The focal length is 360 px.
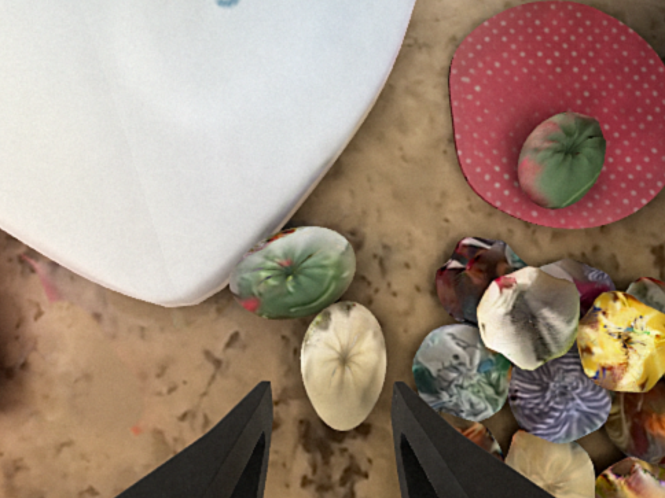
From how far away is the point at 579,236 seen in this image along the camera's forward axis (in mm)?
151

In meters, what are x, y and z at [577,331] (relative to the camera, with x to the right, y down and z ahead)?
(0.091, 0.032, 0.131)

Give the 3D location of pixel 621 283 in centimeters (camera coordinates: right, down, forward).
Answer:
(11.7, 1.5, 14.6)

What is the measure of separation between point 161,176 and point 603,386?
0.556 ft

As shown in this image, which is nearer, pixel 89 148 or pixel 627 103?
pixel 89 148

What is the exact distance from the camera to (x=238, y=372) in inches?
5.30

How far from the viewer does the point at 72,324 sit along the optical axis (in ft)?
0.46

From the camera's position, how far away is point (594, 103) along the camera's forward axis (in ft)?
0.53

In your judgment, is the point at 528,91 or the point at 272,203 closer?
the point at 272,203

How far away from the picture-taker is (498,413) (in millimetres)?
132

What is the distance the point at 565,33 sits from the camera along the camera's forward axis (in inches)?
6.68

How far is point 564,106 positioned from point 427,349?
118mm

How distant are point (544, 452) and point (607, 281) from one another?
70 mm

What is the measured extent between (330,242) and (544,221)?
0.09 m

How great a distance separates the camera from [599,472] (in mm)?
127

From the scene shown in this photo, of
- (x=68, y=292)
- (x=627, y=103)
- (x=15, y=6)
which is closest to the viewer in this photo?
(x=15, y=6)

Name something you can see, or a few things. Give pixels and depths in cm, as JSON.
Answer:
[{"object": "green fabric yo-yo", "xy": [575, 150], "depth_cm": 14.3}, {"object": "red dotted fabric circle", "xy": [525, 47], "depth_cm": 16.8}]

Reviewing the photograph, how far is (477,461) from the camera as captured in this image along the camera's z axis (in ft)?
0.20
